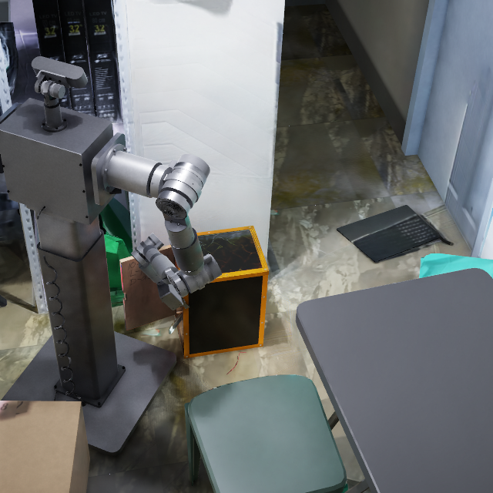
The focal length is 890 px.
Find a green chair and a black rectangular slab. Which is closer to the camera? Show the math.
Green chair: at (280, 435), depth ≈ 261.8 cm
Black rectangular slab: at (390, 232), depth ≈ 391.2 cm
Depths: 261.8 < 391.2
Closer to the camera: green chair
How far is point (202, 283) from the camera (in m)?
2.680
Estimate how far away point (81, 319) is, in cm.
286.9
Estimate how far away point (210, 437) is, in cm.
259.7
